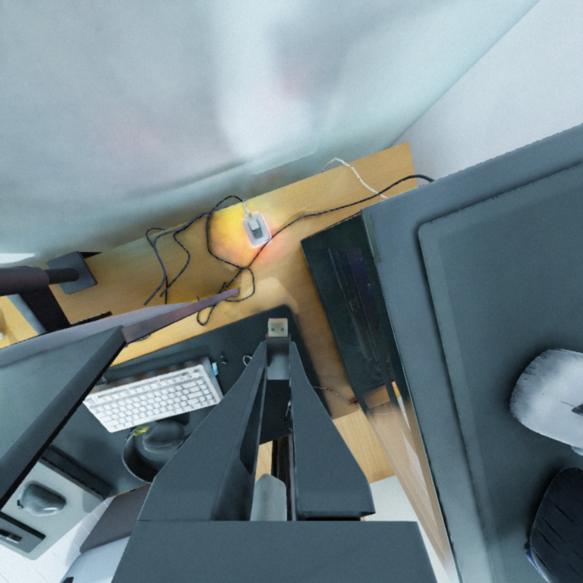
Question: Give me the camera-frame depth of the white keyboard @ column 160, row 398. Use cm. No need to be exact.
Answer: 49 cm

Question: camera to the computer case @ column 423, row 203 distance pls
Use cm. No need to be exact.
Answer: 11 cm

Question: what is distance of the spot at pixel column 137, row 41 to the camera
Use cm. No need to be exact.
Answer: 17 cm

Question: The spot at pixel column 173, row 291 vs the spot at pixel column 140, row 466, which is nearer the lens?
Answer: the spot at pixel column 173, row 291

